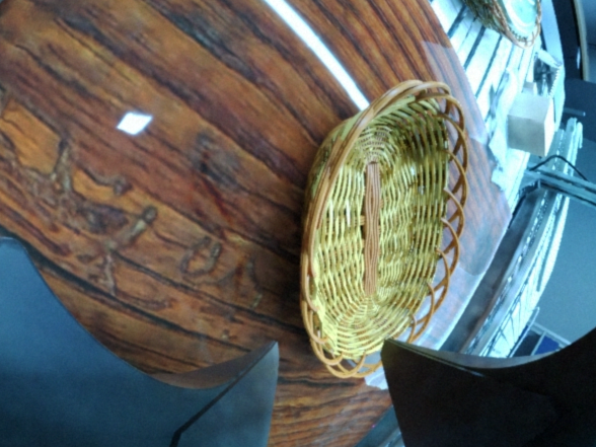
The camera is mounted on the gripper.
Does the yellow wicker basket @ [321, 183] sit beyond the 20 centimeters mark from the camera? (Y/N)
N.
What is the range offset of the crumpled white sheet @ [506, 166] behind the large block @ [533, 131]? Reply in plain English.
My estimate is 5.9 centimeters.
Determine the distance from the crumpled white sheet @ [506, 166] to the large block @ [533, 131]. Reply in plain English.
About 7.0 centimeters.
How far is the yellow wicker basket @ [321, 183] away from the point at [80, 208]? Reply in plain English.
Approximately 10.9 centimeters.
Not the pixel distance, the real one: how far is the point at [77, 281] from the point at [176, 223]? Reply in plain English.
Estimated: 6.2 centimeters.
